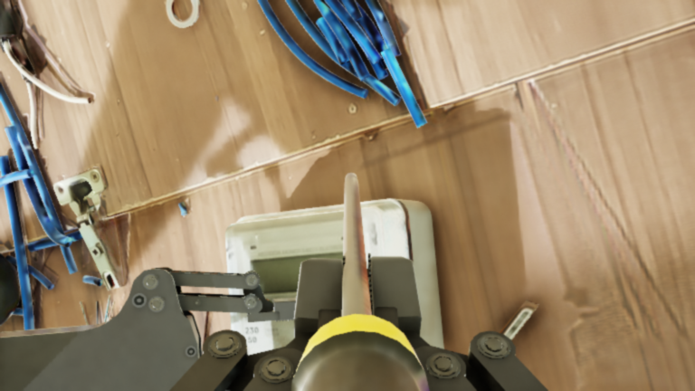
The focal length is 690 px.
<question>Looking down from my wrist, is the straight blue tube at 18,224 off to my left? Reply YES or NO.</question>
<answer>YES</answer>
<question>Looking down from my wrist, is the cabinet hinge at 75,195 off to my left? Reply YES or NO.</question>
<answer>YES</answer>
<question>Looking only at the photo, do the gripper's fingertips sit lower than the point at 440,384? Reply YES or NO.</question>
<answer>NO.</answer>
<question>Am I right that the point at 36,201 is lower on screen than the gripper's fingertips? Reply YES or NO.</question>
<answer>NO.</answer>
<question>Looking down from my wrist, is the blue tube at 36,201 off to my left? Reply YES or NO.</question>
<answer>YES</answer>
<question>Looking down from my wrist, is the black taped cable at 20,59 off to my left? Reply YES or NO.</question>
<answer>YES</answer>
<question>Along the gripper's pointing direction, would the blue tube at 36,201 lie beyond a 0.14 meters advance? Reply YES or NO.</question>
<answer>YES</answer>
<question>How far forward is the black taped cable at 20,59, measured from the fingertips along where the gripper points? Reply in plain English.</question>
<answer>Projected onto the approach axis, the distance from the fingertips to the black taped cable at 20,59 comes to 12.0 inches.</answer>
